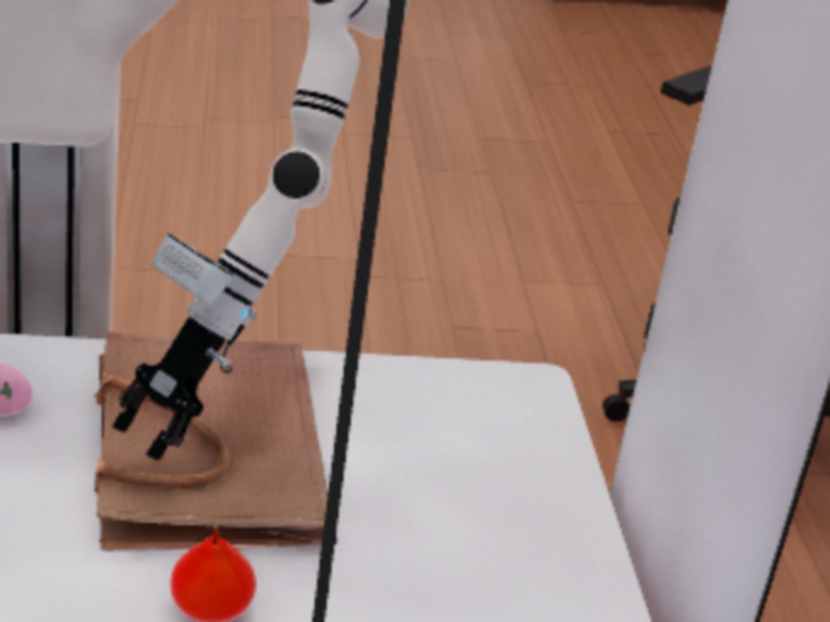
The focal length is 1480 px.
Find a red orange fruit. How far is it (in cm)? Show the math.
Pixel: (228, 589)
Endpoints: (182, 612), (244, 554)
Span in pixels = √((244 - 182)² + (612 - 554)²) = 85 px
Actual span ≈ 8.4 cm
Depth = focal length · actual span / span in pixels = 1480 · 8.4 / 85 = 146.3 cm
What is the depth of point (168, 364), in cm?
159.9
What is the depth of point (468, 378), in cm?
191.4
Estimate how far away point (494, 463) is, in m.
1.764
